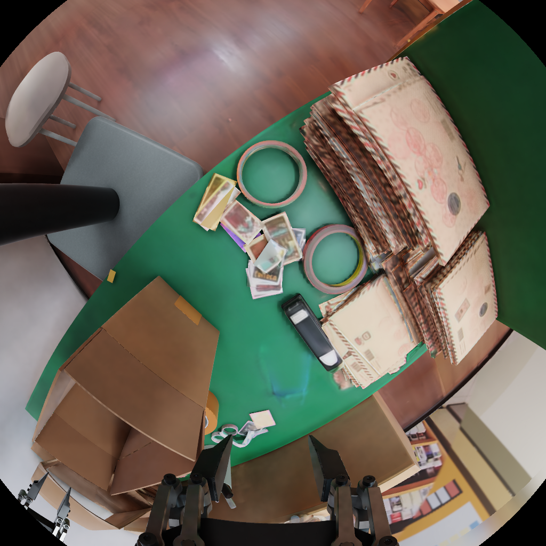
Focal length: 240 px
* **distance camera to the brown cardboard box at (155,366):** 0.181 m.
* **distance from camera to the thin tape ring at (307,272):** 0.309 m.
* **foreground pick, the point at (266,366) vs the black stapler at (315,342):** The black stapler at (315,342).
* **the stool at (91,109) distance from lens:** 0.608 m.
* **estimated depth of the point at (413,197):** 0.184 m.
